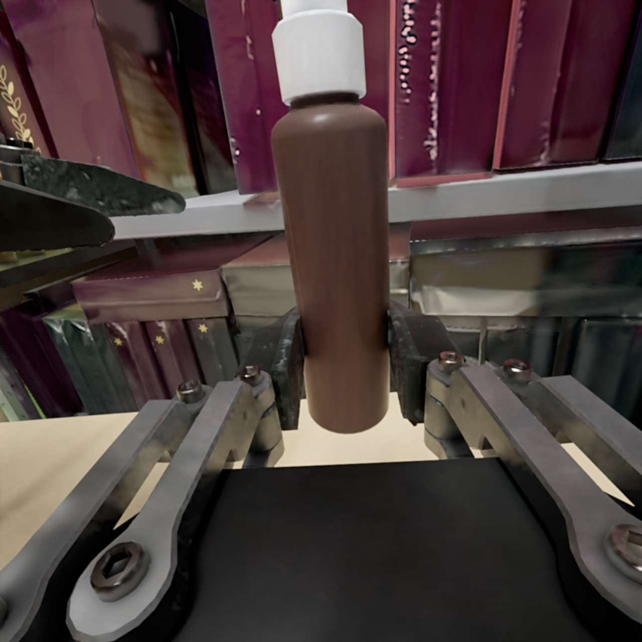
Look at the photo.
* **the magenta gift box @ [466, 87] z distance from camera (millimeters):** 257
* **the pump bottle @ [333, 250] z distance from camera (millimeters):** 98
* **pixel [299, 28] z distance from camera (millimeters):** 80
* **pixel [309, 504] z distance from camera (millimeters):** 49
